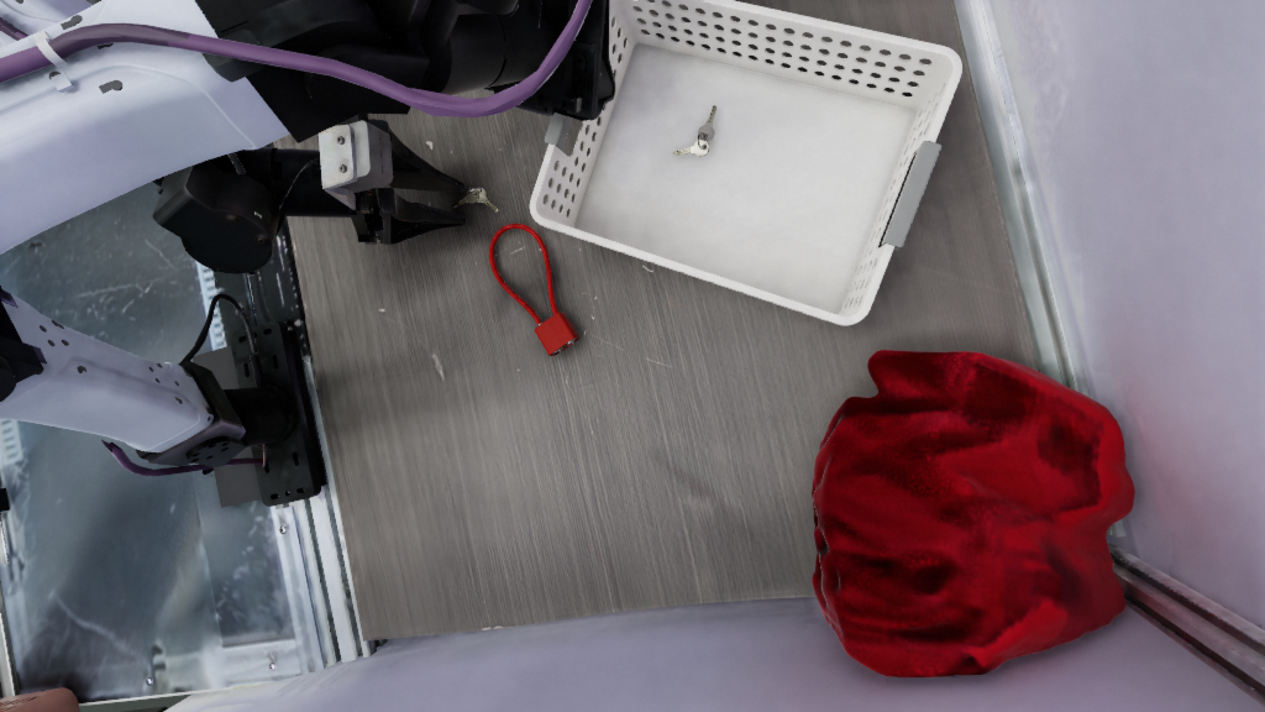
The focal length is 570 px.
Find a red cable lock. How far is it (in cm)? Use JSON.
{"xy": [555, 331], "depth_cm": 54.9}
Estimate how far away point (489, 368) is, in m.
0.59
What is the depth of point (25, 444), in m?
0.74
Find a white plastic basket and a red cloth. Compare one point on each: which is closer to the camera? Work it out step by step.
White plastic basket: pixel (780, 220), depth ~ 51.6 cm
Red cloth: pixel (929, 466), depth ~ 40.5 cm
Comparison: 40.5 < 51.6
Answer: red cloth
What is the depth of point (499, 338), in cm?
58.5
